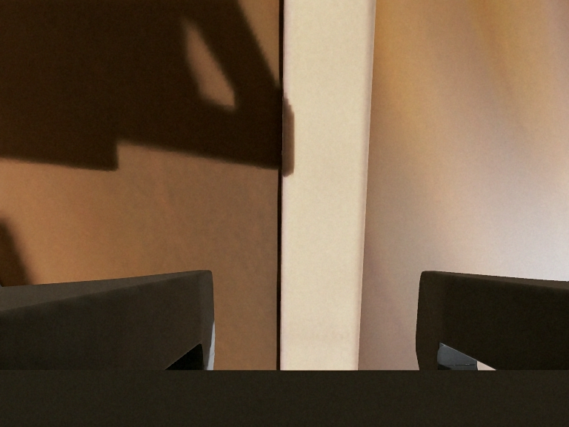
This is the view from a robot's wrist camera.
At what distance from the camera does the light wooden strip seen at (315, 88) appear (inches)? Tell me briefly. Looks like 5.4 inches.
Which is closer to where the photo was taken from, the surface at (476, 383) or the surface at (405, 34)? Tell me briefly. The surface at (476, 383), it seems.
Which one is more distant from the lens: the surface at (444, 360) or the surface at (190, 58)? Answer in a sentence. My answer is the surface at (190, 58).
